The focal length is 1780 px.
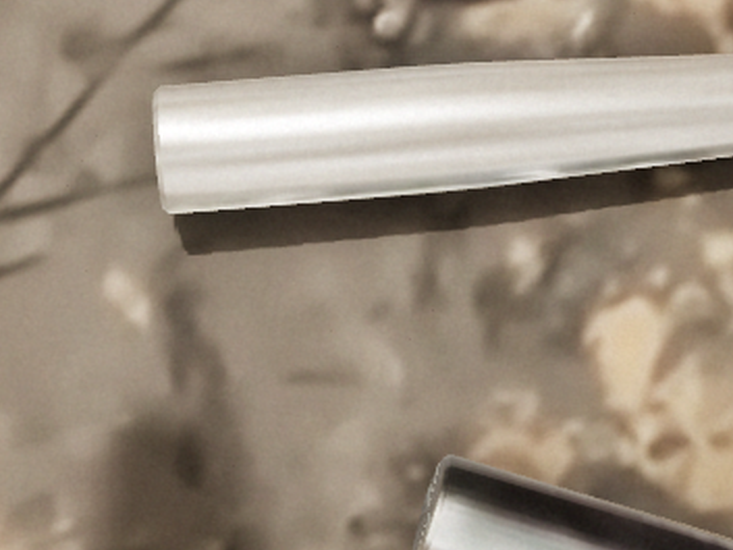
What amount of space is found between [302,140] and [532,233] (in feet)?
0.16

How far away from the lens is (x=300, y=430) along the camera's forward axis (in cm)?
31.2

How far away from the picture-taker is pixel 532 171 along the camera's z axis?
0.966 ft

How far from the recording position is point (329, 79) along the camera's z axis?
0.29 m

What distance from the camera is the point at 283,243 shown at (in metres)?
0.31

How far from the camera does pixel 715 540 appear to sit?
0.30 meters

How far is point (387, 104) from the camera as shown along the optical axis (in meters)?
0.29

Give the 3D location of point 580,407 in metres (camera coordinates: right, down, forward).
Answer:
(0.037, 0.023, 0.313)

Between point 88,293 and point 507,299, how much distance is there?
0.240 feet

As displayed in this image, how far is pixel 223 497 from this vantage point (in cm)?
31.2

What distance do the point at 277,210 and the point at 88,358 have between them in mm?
42

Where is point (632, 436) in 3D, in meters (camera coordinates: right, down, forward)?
(0.046, 0.028, 0.313)

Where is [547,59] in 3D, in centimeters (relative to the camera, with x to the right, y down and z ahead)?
(3.1, -3.7, 30.8)

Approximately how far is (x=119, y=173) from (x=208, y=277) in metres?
0.02

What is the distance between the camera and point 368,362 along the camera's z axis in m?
0.31

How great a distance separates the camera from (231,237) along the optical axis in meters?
0.31

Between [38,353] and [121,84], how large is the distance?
0.05 metres

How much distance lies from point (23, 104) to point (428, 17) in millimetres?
72
